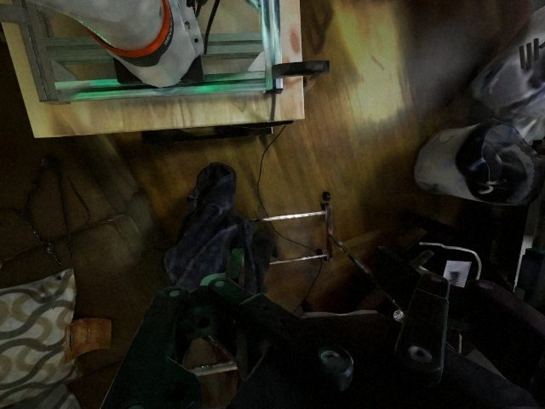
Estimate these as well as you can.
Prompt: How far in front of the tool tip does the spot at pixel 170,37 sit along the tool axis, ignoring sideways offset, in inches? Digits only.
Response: 11.7

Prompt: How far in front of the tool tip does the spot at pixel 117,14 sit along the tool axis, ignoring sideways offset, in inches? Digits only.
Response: 7.2

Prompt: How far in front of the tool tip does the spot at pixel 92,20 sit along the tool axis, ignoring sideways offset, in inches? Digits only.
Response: 6.9

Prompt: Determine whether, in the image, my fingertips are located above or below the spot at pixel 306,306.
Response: above

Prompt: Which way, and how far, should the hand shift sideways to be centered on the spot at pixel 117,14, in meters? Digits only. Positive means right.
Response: -0.196

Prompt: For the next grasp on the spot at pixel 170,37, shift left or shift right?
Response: left

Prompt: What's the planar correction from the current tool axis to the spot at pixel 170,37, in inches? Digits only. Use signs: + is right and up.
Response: (-6.8, 9.4)

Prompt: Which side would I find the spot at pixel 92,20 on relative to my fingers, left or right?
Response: left

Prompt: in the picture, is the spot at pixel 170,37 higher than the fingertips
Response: yes

